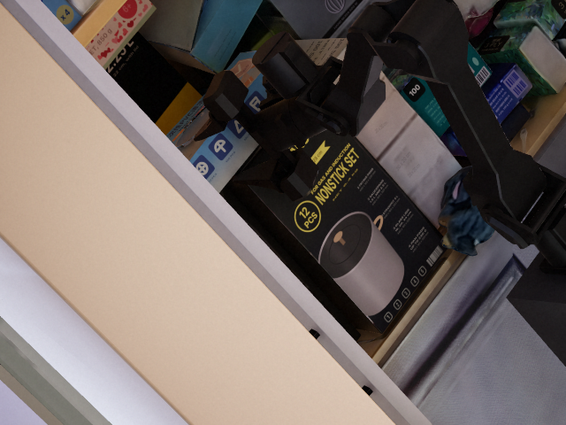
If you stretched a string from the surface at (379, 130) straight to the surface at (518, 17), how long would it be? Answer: In the real scene, the surface at (379, 130) and the surface at (518, 17) are separated by 31 cm, point to point.
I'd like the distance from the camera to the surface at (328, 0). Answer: The estimated depth of the surface at (328, 0) from the camera is 272 cm.
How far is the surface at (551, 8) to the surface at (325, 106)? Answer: As the crow flies, the surface at (551, 8) to the surface at (325, 106) is 65 cm.
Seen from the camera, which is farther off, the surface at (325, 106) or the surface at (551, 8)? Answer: In this photo, of the surface at (325, 106) and the surface at (551, 8), the more distant one is the surface at (551, 8).
